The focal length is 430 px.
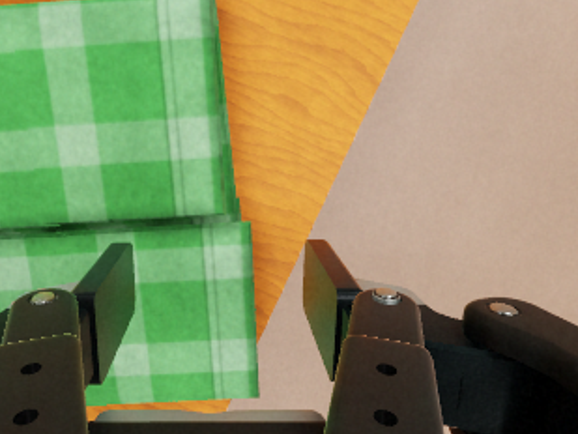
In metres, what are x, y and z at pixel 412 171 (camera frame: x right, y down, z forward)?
(0.073, -0.028, 0.278)

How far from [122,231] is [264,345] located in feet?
0.56

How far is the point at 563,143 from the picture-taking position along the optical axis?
0.936 feet

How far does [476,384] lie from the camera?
0.08m

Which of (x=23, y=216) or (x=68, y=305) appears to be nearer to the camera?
(x=68, y=305)

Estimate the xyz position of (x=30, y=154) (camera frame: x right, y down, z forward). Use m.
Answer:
(-0.092, -0.022, 0.142)

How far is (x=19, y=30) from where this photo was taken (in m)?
0.13

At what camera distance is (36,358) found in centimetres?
5.2

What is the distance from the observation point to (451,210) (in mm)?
288

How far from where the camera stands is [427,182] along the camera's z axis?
0.922 ft

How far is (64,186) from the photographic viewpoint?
0.480 feet

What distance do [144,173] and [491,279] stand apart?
0.802 feet

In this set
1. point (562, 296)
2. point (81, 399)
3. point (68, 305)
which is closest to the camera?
point (81, 399)

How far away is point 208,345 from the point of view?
17.1 cm

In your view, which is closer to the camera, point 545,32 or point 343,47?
point 343,47

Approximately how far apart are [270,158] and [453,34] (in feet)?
0.53

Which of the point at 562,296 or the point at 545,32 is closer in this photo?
the point at 545,32

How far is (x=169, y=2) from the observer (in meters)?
0.14

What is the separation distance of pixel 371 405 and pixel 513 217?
27.7 cm

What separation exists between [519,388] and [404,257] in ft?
0.71

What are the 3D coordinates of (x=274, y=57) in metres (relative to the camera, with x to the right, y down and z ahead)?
(-0.006, -0.057, 0.153)

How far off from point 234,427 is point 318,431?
10 millimetres

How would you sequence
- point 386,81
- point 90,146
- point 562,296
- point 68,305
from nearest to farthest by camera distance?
1. point 68,305
2. point 90,146
3. point 386,81
4. point 562,296
